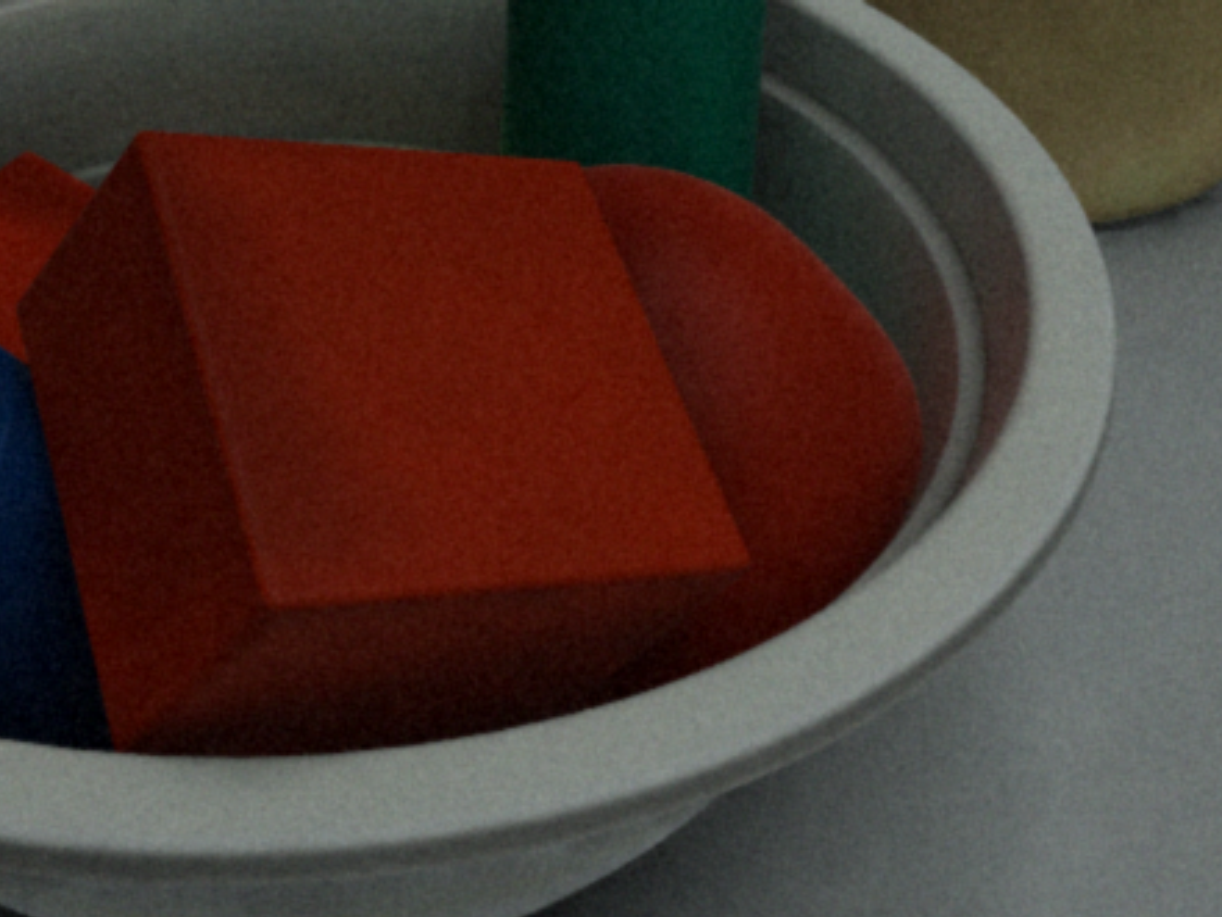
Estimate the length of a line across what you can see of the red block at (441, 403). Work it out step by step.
True size ~ 4.5 cm
Opposite edges: (55, 490), (660, 355)
Apparent size = sqrt((660 - 55)**2 + (490 - 355)**2) = 620 px
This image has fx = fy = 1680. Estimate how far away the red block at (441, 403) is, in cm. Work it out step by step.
Depth = focal length * true size / apparent size = 1680 * 4.5 / 620 = 12.2 cm
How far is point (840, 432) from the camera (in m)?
0.143
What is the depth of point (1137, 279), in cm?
27.0
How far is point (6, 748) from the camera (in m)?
0.108
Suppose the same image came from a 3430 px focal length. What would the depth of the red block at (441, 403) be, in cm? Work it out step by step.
Depth = focal length * true size / apparent size = 3430 * 4.5 / 620 = 24.9 cm
